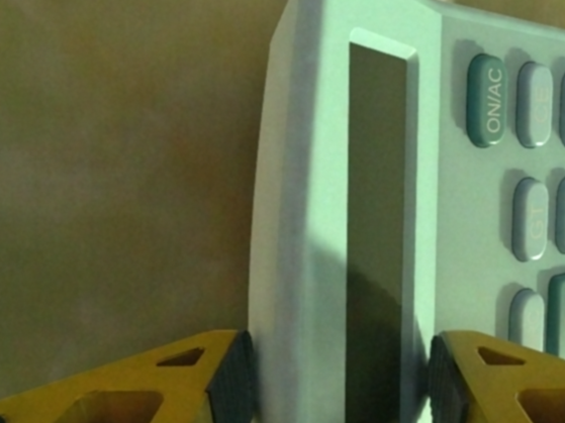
Quick one: how much further out is the spot at pixel (410, 135) than the spot at pixel (304, 70) (centimeters)? Answer: 2.2 centimeters.
At what distance from the camera does the spot at pixel (462, 385) appear (centimeters)? Answer: It's 7.6 centimeters away.
What's the z-distance of the spot at pixel (526, 381) from the camera (centimeters)? Answer: 7.2 centimeters or so.
In this picture, how far from the camera is the spot at pixel (310, 16) (centimeters)? Answer: It's 6.6 centimeters away.
The spot at pixel (507, 236) is how far from the camera (centimeters)? Answer: That's 10.6 centimeters.
the depth at the spot at pixel (196, 313) (centimeters)? Answer: The depth is 13.0 centimeters.
Kindly provide the distance between the spot at pixel (304, 70) and the spot at pixel (507, 236). Answer in centimeters. Answer: 6.0 centimeters or so.
Estimate the true distance between the spot at pixel (196, 313) and the spot at pixel (310, 16). Answer in centimeters. Answer: Close to 8.0 centimeters.
